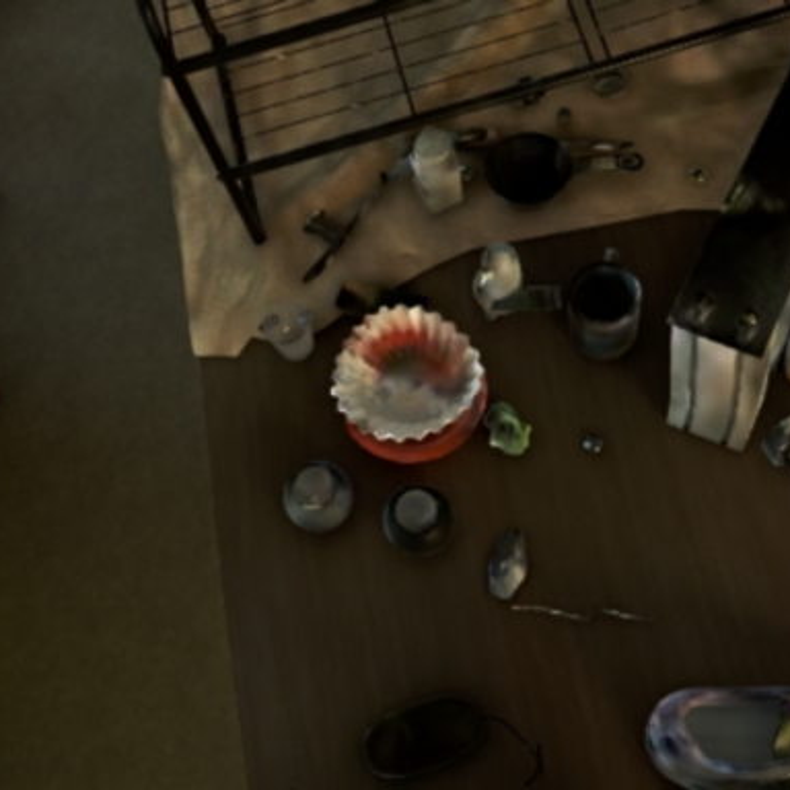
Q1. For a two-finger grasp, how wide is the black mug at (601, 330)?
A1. about 68 mm

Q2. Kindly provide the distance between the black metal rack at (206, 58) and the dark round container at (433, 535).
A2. about 487 mm

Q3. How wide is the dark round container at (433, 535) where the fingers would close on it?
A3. about 67 mm

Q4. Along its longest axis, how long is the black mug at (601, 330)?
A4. about 107 mm

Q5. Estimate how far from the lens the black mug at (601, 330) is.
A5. about 1156 mm

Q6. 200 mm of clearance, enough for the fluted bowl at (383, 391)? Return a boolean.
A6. true

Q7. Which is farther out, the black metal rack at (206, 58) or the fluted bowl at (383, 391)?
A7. the fluted bowl

